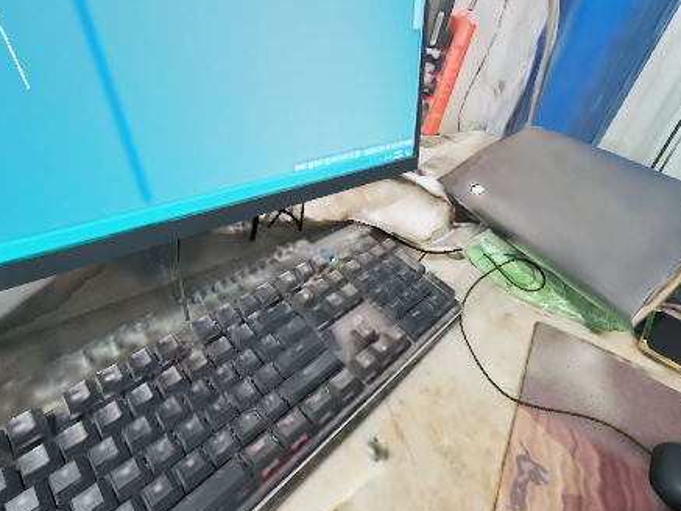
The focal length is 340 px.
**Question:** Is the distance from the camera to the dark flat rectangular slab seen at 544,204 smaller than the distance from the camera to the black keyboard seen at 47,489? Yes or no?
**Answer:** no

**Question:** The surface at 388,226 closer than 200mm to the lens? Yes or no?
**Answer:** no

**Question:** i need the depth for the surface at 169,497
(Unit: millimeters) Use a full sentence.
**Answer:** The surface at 169,497 is at a depth of 196mm.

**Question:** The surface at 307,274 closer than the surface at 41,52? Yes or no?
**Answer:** no

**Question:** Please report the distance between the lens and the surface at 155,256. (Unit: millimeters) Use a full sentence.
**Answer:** Measured from the camera, the surface at 155,256 is 346mm away.

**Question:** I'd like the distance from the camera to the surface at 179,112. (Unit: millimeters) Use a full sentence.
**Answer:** From the lens, the surface at 179,112 is about 213mm away.

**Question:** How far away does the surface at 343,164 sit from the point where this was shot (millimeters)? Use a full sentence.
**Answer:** The camera sees the surface at 343,164 at a depth of 299mm.

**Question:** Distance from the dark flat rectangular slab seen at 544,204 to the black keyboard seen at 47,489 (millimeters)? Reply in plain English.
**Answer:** Straight-line distance, the black keyboard seen at 47,489 to the dark flat rectangular slab seen at 544,204: 503mm.

